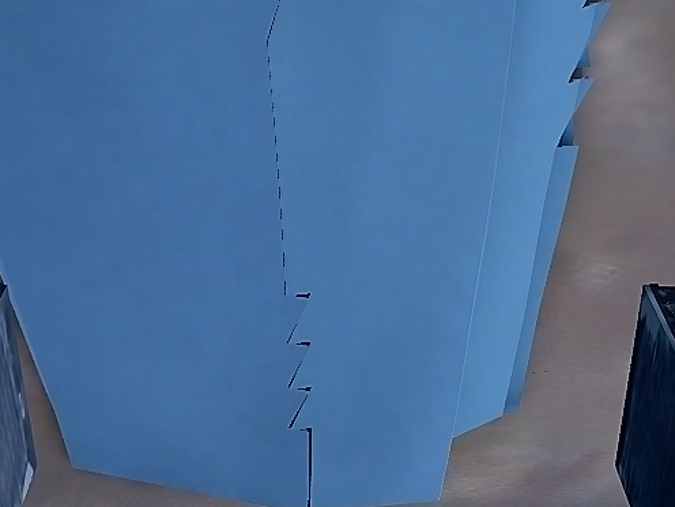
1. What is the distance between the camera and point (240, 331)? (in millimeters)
321 mm
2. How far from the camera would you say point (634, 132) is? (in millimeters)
320 mm
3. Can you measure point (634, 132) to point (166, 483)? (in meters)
0.191 m
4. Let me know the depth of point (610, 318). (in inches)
15.1 in
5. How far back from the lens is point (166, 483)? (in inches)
15.6 in
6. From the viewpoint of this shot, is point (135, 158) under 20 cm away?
No
